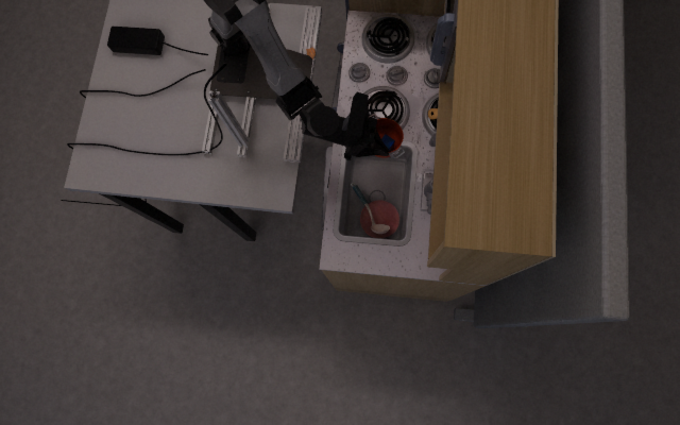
> Tell me which of the power supply seen at (136, 39) and the point at (252, 337) sits nearer to the lens.
A. the power supply seen at (136, 39)
B. the point at (252, 337)
A
> Let me know the depth of the point at (418, 255).
A. 240 centimetres
B. 122 centimetres
C. 474 centimetres
B
> How big is the depth gap between the point at (330, 292) and the pink plate seen at (386, 216)?
A. 23 centimetres
B. 50 centimetres
C. 11 centimetres
B
> Give the 3D distance separating the point at (252, 337) and the power supply seen at (136, 39).
A. 101 centimetres
B. 143 centimetres
A
